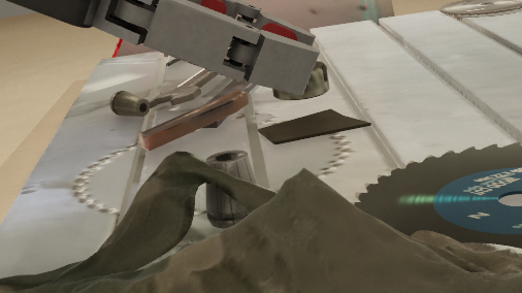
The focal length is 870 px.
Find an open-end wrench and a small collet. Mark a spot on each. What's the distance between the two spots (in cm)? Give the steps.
Open-end wrench: at (190, 93), depth ~ 79.1 cm
Small collet: at (135, 107), depth ~ 76.8 cm
Gap across the image ~ 4.7 cm
Depth gap = 79.1 - 76.8 = 2.3 cm
Distance = sqrt(gap across the image**2 + depth gap**2) = sqrt(4.7**2 + 2.3**2) = 5.2 cm
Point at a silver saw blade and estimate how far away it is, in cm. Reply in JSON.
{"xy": [509, 2], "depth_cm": 107.4}
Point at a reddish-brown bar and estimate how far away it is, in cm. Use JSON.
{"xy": [207, 116], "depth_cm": 70.0}
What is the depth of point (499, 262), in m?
0.381
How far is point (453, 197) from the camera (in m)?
0.492
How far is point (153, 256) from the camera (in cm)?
43.5
